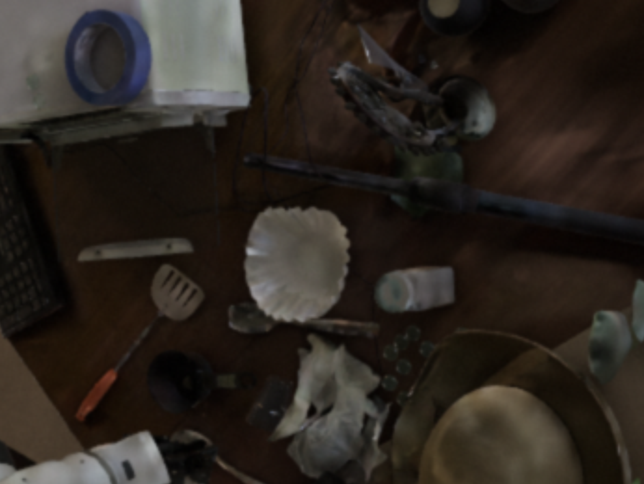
(1) how far behind the jar located at 391,285, depth-wise, is the black keyboard located at 8,218? Use a full sentence.
Solution: The black keyboard located at 8,218 is more remote from the camera than the jar located at 391,285 by 0.43 m.
(2) What's the range from the camera to point 283,483? Use a full sentence.
Solution: From where the picture was taken, point 283,483 is about 1.67 m away.
(3) Point 110,328 closer than point 430,82? Yes or no?
Solution: no
(4) How far back from the lens is point 23,69? Tell me briefly.
Solution: Along the camera's viewing axis, point 23,69 is 1.59 m out.
(5) Give me the depth of the white crumpled cloth located at 321,384. Use a full sentence.
Solution: From the lens, the white crumpled cloth located at 321,384 is about 1.61 m away.
(6) Need depth of point 354,324 from the camera. Tell me briefly.
Solution: Point 354,324 sits 1.60 m from the camera.
(7) Is point 324,71 less than 0.98 m out from the lens? Yes or no?
Solution: no
